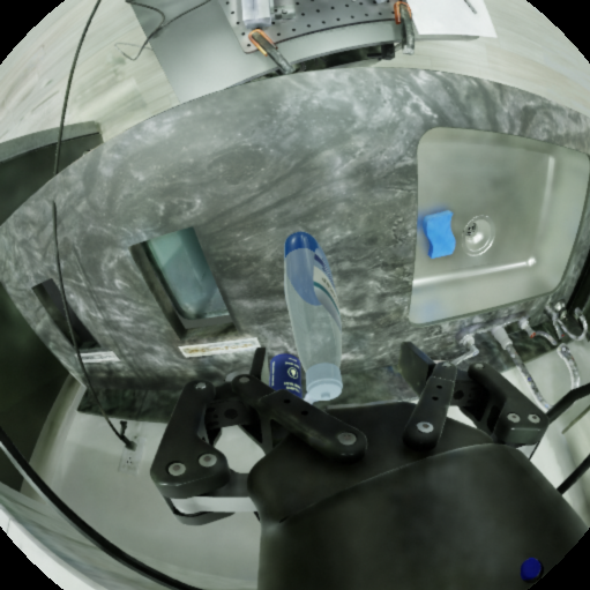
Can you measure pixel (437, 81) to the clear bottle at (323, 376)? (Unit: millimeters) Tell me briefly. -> Looks like 400 millimeters.
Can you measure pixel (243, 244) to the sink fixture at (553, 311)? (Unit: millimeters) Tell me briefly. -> Looks like 819 millimeters.
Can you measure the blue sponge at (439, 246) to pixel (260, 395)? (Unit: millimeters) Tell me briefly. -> Looks like 577 millimeters.
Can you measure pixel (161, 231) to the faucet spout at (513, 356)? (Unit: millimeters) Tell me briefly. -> Looks like 759 millimeters.
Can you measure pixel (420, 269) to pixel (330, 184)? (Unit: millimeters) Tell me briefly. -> Looks like 379 millimeters.
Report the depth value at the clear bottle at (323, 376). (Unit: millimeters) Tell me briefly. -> About 208 millimeters from the camera.
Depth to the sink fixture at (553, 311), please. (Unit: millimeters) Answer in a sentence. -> It's about 465 millimeters away.
